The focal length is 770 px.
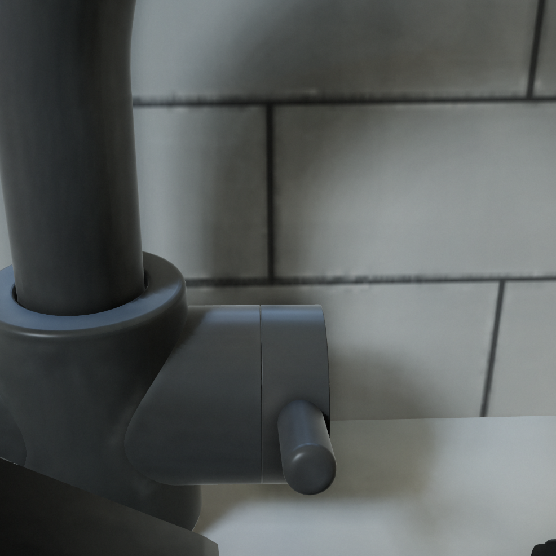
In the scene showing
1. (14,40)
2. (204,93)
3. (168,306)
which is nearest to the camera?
(14,40)

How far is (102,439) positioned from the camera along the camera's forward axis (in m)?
0.12

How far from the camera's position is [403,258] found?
159mm

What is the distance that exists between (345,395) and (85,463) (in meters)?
0.07

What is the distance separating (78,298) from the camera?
11.7 centimetres

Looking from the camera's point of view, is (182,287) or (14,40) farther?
(182,287)

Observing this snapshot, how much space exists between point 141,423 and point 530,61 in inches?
3.76

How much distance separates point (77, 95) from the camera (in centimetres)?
10.4

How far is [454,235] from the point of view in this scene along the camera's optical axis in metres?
0.16

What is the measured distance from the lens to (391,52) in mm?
141

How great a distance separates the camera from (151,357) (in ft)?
0.40

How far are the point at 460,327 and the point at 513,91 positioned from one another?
51 mm

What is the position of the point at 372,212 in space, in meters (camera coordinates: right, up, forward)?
(0.019, 0.013, 0.155)

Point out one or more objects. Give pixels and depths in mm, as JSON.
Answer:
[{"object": "tap spout", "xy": [68, 150], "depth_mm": 107}, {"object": "tap lever", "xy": [293, 432], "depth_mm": 111}]

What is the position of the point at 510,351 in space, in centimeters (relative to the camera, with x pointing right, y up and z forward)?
(5.1, -1.6, 16.9)

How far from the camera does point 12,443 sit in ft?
0.40

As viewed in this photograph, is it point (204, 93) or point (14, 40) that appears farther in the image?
point (204, 93)

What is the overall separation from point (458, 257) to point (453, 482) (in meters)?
0.05
